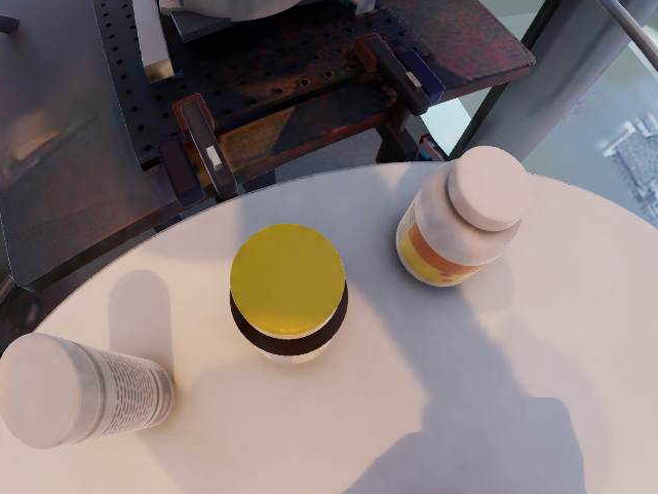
Estimate the distance from the camera to the spot at pixel (210,343). Reply in plain English. -> Roughly 235mm.
How much further from the camera does the spot at pixel (107,327) appear to be than the tall white cylindrical bottle at (139,394)? Reply in plain English. -> 66mm more distance.
Please tell me the depth of the spot at pixel (657,486) as seen from the camera. Reply in plain English. -> It's about 214mm away.
